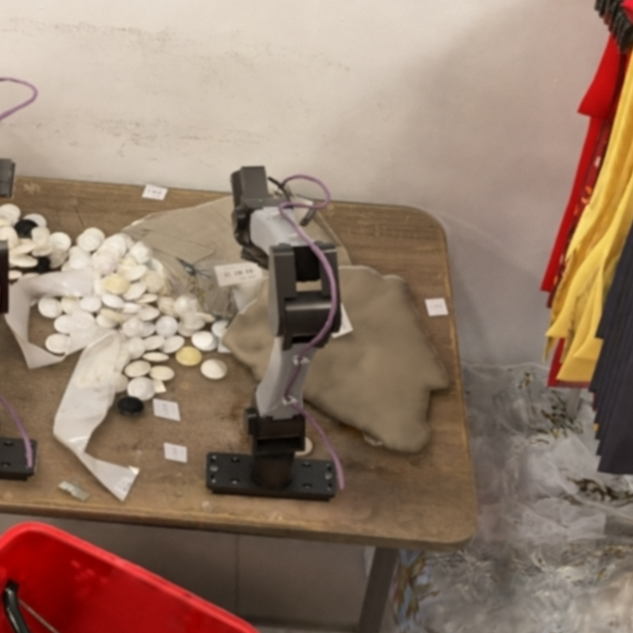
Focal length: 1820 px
(1) Tell me if the long whitish strip seen at (90, 380) is nearer to the camera than 7 m. Format: JSON
Solution: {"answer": true}
(2) Tell me if the spot at (105, 390) is nearer to the camera than 7 m. Format: JSON
Solution: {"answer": true}
(3) Tell me if the spot at (411, 559) is nearer to the camera than 5 m. Format: JSON
Solution: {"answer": true}
